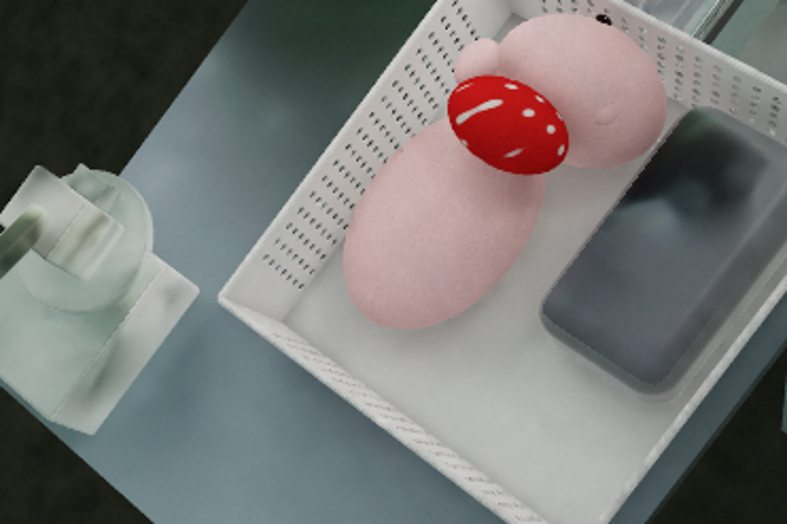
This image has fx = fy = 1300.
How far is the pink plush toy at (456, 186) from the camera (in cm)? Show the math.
Actual span ≈ 26.5 cm
Edge pixels: (345, 285), (627, 36)
Apparent span = √((627 - 345)² + (285 - 36)²) = 376 px
Distance from the camera = focal length × actual span / apparent span = 1300 × 26.5 / 376 = 91.6 cm
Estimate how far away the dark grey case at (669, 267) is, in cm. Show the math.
Actual span ≈ 19.3 cm
Edge pixels: (594, 368), (769, 137)
Apparent span = √((769 - 594)² + (368 - 137)²) = 290 px
Distance from the camera = focal length × actual span / apparent span = 1300 × 19.3 / 290 = 86.5 cm
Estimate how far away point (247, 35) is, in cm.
114.1
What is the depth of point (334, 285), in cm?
104.9
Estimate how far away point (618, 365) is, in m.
0.88
